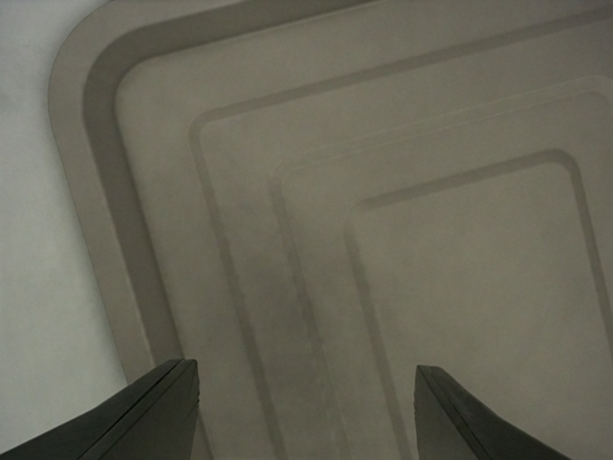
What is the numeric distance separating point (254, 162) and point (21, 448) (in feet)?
0.506

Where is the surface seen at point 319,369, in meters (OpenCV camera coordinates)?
(0.005, 0.050, 0.244)

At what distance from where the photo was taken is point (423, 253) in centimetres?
24.3

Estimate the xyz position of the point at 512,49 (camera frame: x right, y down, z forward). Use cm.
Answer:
(7.3, -6.4, 23.9)

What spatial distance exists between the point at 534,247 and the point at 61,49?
0.581ft

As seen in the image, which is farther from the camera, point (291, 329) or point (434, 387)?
point (291, 329)

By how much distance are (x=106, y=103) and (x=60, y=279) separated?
6.3cm

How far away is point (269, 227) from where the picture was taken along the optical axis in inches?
9.38

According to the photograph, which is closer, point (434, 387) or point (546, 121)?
point (434, 387)

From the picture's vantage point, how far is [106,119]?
229 millimetres

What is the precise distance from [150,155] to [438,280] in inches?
4.39

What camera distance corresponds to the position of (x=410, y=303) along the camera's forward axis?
9.60 inches

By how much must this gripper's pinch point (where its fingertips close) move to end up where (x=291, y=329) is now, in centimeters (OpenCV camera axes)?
(-0.4, 0.8, 10.0)

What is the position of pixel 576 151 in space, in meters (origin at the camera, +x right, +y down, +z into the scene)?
(0.098, -0.029, 0.245)

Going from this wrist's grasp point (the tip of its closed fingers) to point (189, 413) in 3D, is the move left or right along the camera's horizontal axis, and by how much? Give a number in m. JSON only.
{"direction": "left", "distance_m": 0.024}

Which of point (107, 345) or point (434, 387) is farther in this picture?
point (107, 345)

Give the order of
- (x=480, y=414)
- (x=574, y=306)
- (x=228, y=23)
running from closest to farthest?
(x=480, y=414)
(x=228, y=23)
(x=574, y=306)

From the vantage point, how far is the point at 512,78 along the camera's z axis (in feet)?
0.788

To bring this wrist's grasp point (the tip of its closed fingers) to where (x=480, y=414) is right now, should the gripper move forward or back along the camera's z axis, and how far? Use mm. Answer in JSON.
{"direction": "back", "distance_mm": 33}

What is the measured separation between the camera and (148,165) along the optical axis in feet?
0.771

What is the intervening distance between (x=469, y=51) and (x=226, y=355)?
0.455 ft

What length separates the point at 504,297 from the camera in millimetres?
246

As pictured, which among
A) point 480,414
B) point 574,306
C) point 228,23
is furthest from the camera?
point 574,306

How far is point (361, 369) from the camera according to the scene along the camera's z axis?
246mm

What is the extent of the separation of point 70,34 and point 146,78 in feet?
0.092

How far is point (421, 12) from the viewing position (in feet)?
0.779

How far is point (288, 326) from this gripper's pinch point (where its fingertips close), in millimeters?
100
